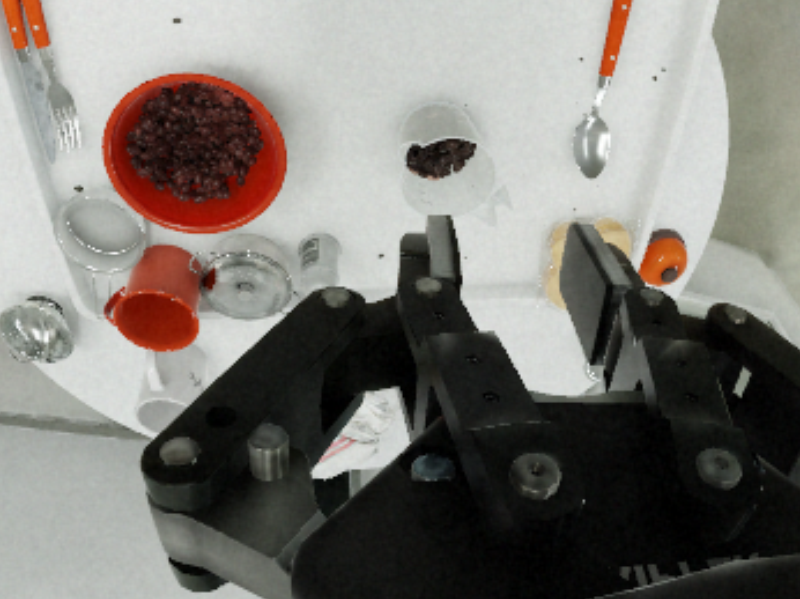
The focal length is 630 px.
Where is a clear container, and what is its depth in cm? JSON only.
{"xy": [428, 197], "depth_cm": 56.7}
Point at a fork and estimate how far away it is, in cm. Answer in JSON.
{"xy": [38, 19], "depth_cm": 46.1}
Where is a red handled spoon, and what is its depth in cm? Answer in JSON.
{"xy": [588, 160], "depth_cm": 60.2}
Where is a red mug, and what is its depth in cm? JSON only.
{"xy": [153, 327], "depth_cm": 65.5}
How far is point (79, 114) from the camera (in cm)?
53.8
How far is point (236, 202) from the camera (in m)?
0.580
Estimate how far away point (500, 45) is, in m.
0.531
